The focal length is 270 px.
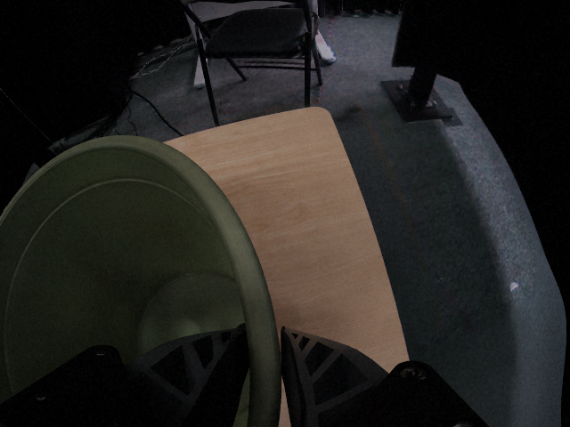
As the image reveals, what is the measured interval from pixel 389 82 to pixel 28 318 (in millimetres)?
1555

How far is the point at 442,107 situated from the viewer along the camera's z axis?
1157 mm

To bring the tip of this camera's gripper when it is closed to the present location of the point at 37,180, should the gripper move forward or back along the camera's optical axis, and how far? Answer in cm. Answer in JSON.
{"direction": "forward", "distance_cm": 2.3}

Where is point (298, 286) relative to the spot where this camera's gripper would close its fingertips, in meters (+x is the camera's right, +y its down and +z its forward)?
(0.023, 0.030, 0.207)

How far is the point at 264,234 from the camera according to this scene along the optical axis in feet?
1.102

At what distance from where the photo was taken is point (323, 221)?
0.336m

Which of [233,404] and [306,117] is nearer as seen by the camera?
[233,404]

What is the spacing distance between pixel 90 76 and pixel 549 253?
86.05 inches

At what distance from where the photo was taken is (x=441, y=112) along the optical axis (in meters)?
1.142

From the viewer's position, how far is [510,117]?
74.6 centimetres

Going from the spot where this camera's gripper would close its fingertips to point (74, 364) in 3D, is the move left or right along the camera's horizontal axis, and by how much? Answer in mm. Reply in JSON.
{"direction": "left", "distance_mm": 32}

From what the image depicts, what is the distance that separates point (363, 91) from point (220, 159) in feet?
3.717

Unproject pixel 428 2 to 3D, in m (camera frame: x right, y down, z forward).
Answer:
(0.583, -0.857, 0.755)

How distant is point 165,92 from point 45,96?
0.754m

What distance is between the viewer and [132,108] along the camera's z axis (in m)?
1.386

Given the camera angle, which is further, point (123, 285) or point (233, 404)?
point (123, 285)

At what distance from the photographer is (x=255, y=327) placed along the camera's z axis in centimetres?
7.5

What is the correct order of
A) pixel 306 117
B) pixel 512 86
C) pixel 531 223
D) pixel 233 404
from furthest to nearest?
pixel 531 223, pixel 512 86, pixel 306 117, pixel 233 404

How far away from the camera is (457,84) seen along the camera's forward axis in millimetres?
1251

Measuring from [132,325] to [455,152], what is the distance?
1.311 metres

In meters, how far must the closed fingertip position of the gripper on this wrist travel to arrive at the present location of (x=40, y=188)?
0.171

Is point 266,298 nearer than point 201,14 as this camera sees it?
Yes

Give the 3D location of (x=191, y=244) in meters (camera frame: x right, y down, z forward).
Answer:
(-0.076, 0.025, 0.213)

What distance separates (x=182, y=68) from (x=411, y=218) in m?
1.594

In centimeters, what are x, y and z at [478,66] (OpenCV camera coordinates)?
(82.6, -62.9, 83.1)

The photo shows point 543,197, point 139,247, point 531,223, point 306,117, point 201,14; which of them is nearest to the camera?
point 139,247

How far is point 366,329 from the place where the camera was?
27.7 centimetres
